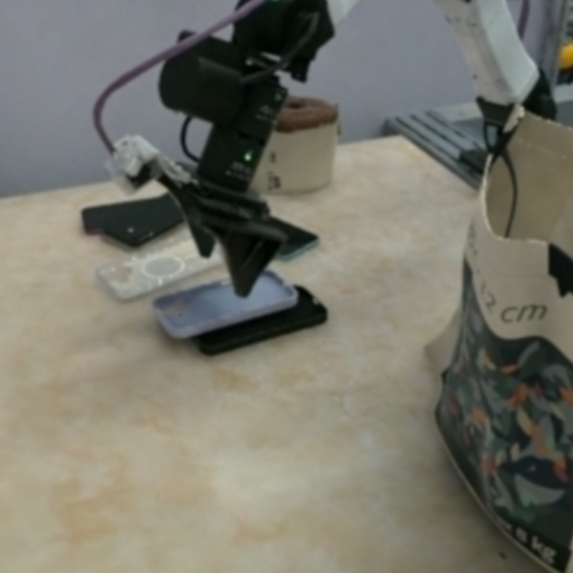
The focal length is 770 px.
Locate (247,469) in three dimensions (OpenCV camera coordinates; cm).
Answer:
(-3.4, 15.7, 64.9)

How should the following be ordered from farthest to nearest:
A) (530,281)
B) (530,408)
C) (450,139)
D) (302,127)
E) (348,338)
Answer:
1. (450,139)
2. (302,127)
3. (348,338)
4. (530,408)
5. (530,281)

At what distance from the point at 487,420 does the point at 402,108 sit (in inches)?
36.58

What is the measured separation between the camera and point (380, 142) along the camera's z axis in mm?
1291

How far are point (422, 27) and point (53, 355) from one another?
874mm

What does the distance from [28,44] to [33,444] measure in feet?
2.244

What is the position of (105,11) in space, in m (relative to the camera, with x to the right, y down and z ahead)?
(-0.267, -0.403, 1.141)

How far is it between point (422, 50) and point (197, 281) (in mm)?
675

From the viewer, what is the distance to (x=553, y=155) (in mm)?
642

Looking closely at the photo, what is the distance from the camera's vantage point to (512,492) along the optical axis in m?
0.551

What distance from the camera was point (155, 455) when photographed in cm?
66.5

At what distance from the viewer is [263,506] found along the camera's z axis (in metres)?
0.613

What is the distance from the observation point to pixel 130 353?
796mm

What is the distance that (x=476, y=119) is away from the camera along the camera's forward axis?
1.359 meters

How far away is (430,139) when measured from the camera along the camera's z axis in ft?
4.225

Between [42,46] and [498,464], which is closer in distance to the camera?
[498,464]

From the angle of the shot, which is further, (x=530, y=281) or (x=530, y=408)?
(x=530, y=408)
